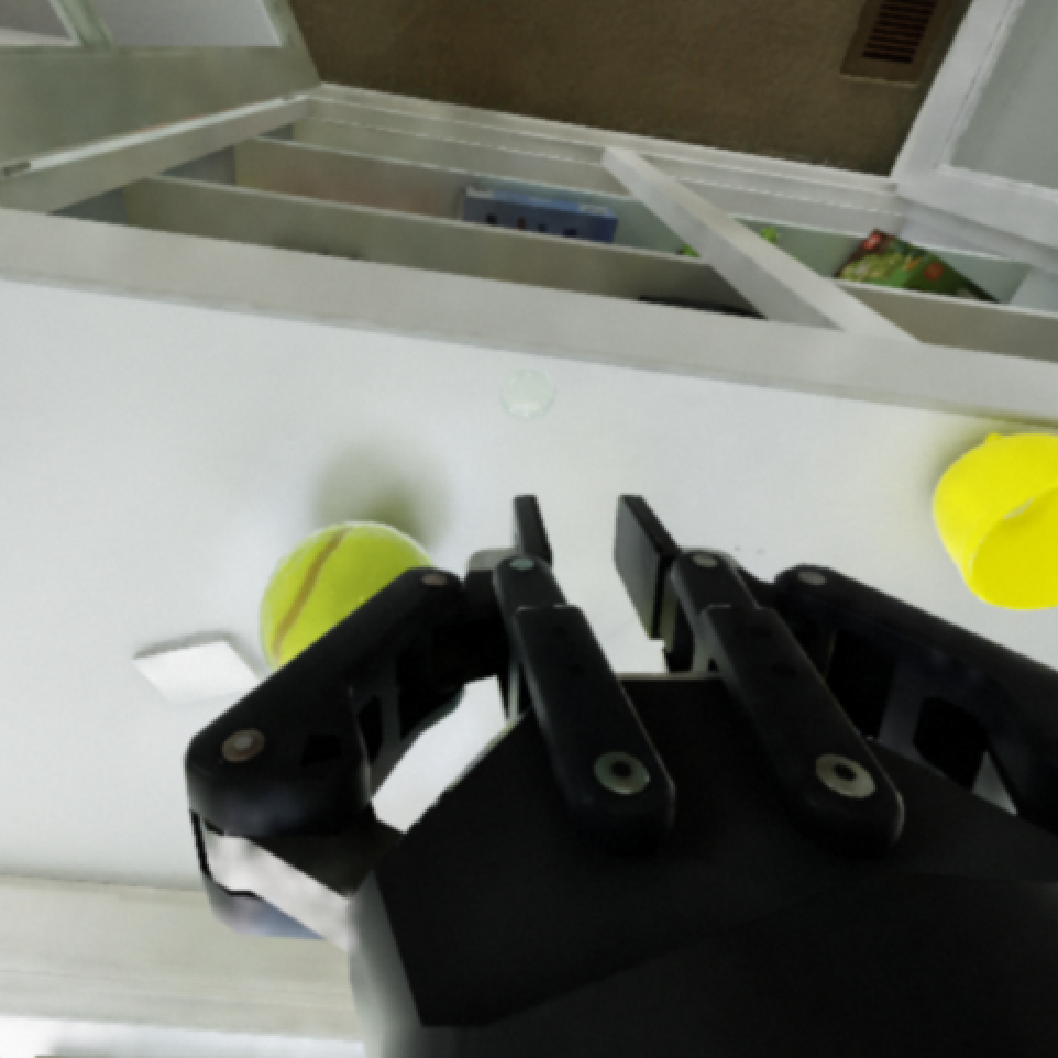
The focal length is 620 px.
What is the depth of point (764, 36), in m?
1.038
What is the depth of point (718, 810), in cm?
7.2
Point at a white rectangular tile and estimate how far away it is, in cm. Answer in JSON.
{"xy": [201, 669], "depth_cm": 28.0}
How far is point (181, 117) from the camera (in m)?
0.529
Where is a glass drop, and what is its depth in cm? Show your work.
Position in the image: (535, 388)
Edges: (507, 413), (547, 372)
Apparent size = sqrt((547 - 507)**2 + (413 - 372)**2) = 57 px
Physical size ~ 1.8 cm
Depth = focal length * physical size / apparent size = 620 * 1.8 / 57 = 19.6 cm
